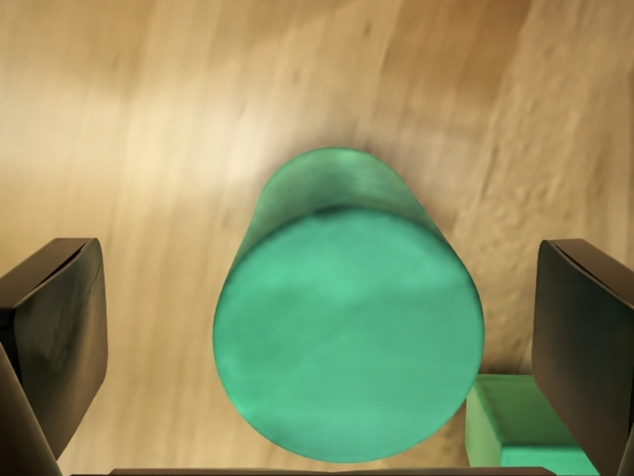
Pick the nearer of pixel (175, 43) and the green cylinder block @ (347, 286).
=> The green cylinder block @ (347, 286).
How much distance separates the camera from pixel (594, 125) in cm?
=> About 18.2cm.
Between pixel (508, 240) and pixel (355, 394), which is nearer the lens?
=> Pixel (355, 394).
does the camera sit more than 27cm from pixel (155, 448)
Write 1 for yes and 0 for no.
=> 0
